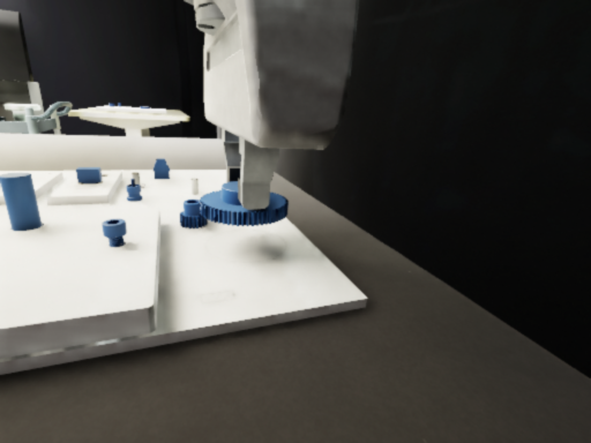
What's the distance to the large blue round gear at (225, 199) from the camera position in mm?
about 220 mm

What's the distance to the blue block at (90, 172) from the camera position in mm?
about 345 mm

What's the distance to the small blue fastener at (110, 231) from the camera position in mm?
about 190 mm

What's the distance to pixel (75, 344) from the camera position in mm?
about 135 mm

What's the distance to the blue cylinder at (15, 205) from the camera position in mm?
about 204 mm

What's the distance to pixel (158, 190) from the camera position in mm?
about 370 mm

